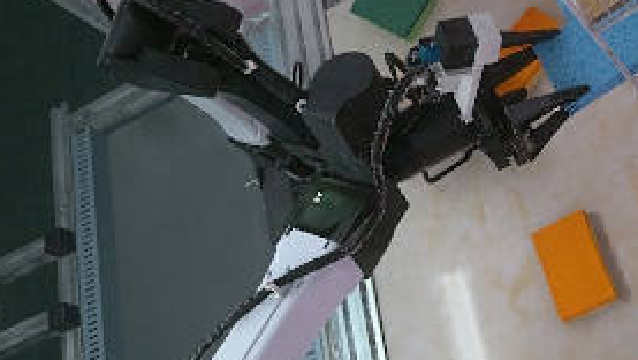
Input: Is the surface at (x=314, y=1) nearer the camera than the orange cleaning sponge at pixel (x=579, y=268), or is it the reverse? Answer in a sentence.
Output: I'd say the orange cleaning sponge at pixel (x=579, y=268).
Input: Find the distance between the orange cleaning sponge at pixel (x=579, y=268) and the surface at (x=137, y=42). Give it in centimetres. Answer in a sentence.
Output: The distance is about 52.0 cm.
Input: The surface at (x=314, y=1) is how far from the surface at (x=123, y=19), in centimetres? Answer in a sentence.
Output: The distance is about 52.6 cm.
Input: camera to the surface at (x=533, y=261) distance pls
Give it in centimetres. Tell me briefly.
Output: Close to 117.8 cm.
